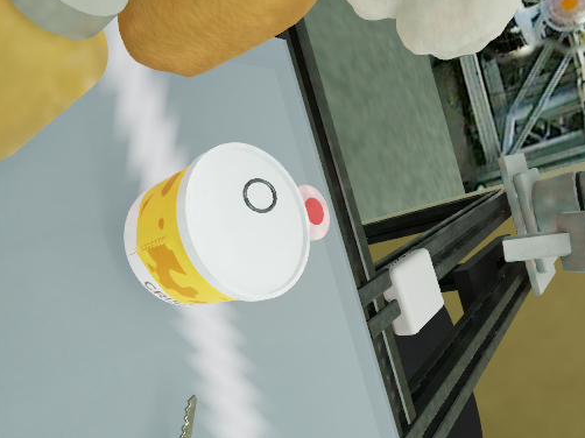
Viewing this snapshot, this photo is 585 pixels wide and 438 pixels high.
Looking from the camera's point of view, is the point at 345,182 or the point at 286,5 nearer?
the point at 286,5

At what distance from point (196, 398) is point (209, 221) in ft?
0.287

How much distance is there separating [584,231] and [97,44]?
0.395 m

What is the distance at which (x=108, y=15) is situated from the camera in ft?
0.372

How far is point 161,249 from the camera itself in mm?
182

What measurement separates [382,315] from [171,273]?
20.1 cm

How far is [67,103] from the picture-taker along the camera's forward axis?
139 millimetres

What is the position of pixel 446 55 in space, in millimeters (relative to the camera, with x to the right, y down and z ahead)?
(69, -73, 194)

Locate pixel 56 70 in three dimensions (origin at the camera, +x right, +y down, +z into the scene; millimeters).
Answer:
(-60, -38, 125)

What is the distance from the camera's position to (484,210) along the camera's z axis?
1.859 feet

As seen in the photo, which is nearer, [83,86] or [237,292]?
[83,86]

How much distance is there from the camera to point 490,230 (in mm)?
567

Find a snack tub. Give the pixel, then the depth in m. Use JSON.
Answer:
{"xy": [225, 210], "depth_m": 0.183}

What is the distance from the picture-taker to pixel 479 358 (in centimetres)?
46.0

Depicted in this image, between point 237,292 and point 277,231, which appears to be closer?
point 237,292

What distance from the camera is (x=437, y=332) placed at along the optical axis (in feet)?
3.173

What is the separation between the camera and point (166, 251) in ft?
0.592

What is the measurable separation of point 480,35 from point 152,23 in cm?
13.6
